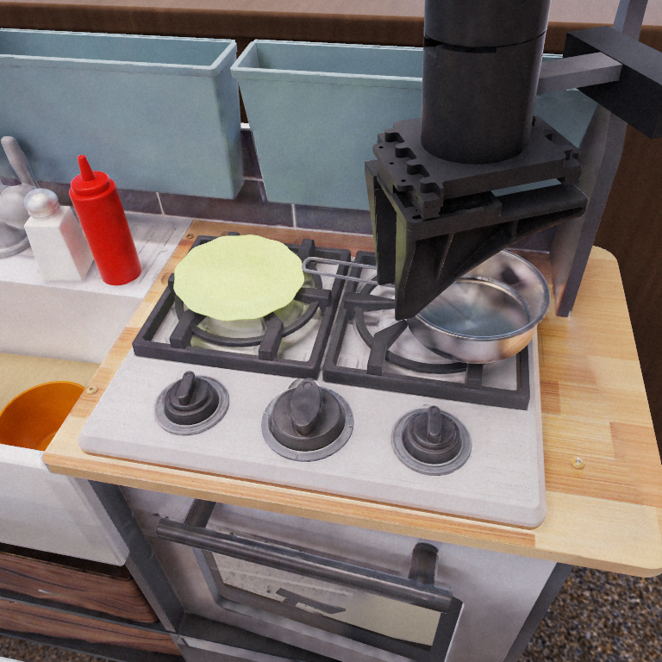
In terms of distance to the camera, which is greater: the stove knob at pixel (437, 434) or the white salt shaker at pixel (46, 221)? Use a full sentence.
Comparing how far the stove knob at pixel (437, 434) and the white salt shaker at pixel (46, 221) are from the camera, the farther is the white salt shaker.

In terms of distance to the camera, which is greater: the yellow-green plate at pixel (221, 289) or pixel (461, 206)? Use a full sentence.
Comparing how far the yellow-green plate at pixel (221, 289) and pixel (461, 206) are from the camera, the farther is the yellow-green plate at pixel (221, 289).

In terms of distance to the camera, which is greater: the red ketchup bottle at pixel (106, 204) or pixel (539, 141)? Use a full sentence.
Comparing how far the red ketchup bottle at pixel (106, 204) and pixel (539, 141) are from the camera, the farther is the red ketchup bottle at pixel (106, 204).

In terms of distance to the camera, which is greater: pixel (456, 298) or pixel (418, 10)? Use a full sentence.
Comparing how far pixel (456, 298) and pixel (418, 10) are from the camera, the farther is pixel (418, 10).

